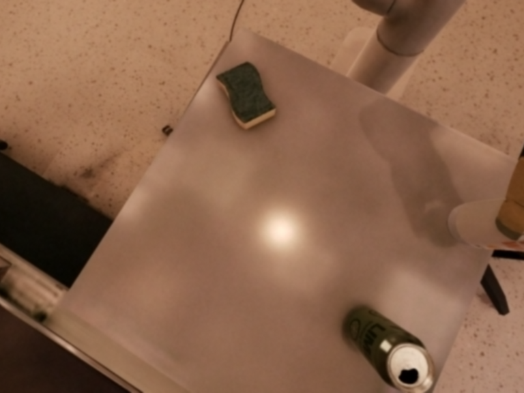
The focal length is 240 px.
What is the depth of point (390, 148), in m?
0.43
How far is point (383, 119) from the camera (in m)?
0.44
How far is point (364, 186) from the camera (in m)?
0.42
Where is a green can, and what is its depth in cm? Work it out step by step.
Pixel: (387, 348)
Edges: (373, 367), (409, 332)
Span in the image = √((409 - 373)² + (367 - 332)²) = 50 px
Physical span ≈ 6.2 cm
Distance = focal length × physical span / span in the image = 240 × 6.2 / 50 = 29.8 cm
